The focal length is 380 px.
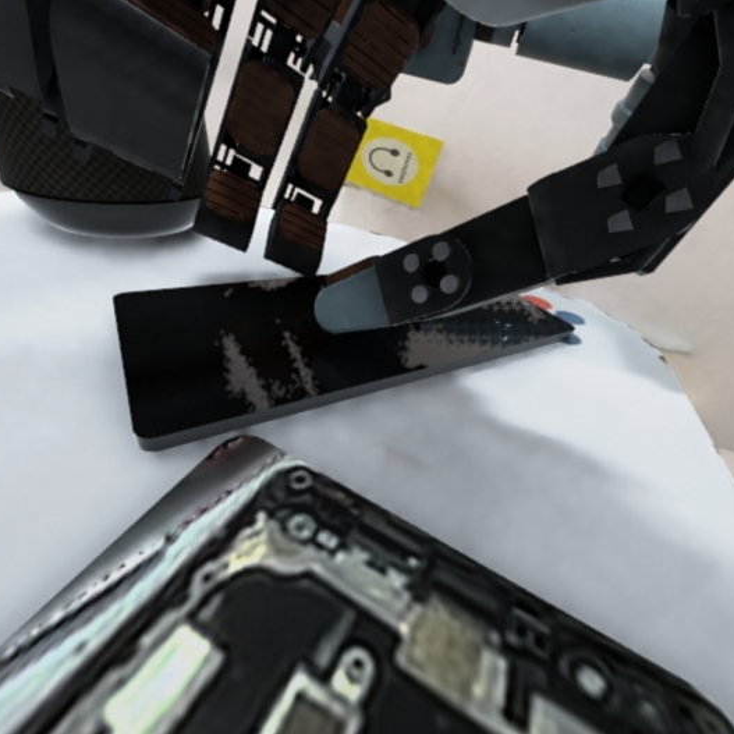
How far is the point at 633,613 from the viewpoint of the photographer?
64 mm

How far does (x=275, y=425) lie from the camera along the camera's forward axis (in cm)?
8.9

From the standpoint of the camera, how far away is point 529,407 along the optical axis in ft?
0.357

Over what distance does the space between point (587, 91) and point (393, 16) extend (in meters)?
0.959

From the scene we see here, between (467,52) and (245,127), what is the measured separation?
271 mm

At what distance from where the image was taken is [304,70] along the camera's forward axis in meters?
0.135

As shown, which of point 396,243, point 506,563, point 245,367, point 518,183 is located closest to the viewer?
point 506,563

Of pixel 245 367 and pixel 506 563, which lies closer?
pixel 506 563

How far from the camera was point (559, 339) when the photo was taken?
0.467 feet

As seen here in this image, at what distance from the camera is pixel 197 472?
0.070m

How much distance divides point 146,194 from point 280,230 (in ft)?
0.218

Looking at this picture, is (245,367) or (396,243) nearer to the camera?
(245,367)

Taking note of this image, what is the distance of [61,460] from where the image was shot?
74 mm

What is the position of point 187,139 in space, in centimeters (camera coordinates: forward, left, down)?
(6.9, 3.3, -4.1)

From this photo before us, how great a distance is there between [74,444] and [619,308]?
119.5cm

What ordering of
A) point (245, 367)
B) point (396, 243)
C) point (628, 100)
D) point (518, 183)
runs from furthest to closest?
1. point (518, 183)
2. point (628, 100)
3. point (396, 243)
4. point (245, 367)

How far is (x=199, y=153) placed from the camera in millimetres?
173

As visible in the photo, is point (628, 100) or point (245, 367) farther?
point (628, 100)

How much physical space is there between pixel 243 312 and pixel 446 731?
0.111 metres

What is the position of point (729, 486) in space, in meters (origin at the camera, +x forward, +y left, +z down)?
(0.093, -0.088, 0.029)

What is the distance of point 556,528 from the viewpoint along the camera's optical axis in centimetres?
7.6

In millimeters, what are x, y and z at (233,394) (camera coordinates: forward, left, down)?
(89, 32, 7)

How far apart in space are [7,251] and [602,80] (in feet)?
3.442
